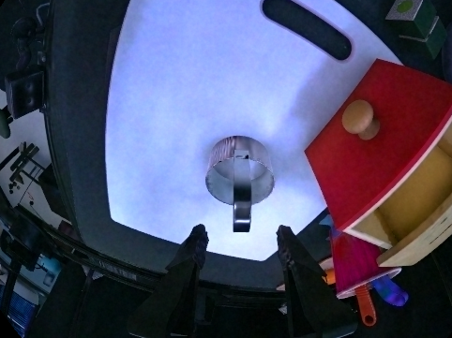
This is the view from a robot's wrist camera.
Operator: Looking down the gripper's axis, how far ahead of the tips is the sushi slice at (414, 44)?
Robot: Around 5.9 centimeters
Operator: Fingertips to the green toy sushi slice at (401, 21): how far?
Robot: Around 20.5 centimeters
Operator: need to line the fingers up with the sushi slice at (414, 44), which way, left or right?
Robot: Right
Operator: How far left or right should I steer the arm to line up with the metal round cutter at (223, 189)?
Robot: Left by 1.6 centimeters
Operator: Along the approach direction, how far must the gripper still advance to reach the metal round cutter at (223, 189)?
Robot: Around 5.7 centimeters
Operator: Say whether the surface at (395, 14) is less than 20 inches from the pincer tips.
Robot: Yes
